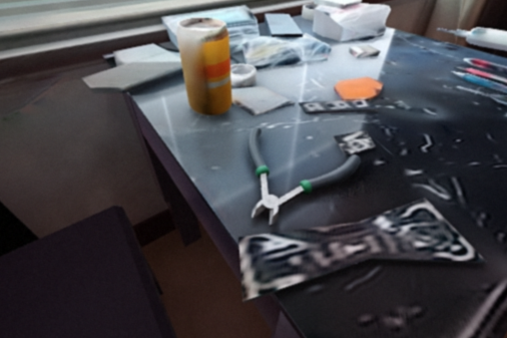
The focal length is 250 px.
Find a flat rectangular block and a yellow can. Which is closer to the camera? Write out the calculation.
Flat rectangular block: at (277, 25), depth ≈ 50.4 cm
Yellow can: at (204, 89), depth ≈ 27.1 cm
Depths: 27.1 < 50.4
Closer: yellow can
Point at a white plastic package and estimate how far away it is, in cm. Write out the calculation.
Location: (358, 20)
Edges: (313, 22), (385, 22)
Apparent size = 385 - 313 = 72 px
Actual size ≈ 14.3 cm
Distance = focal length × actual size / apparent size = 250 × 14.3 / 72 = 49.7 cm
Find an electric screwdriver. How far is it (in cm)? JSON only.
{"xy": [487, 34], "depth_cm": 39.6}
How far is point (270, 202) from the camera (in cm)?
19.2
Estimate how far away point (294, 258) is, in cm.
16.4
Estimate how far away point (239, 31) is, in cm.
48.6
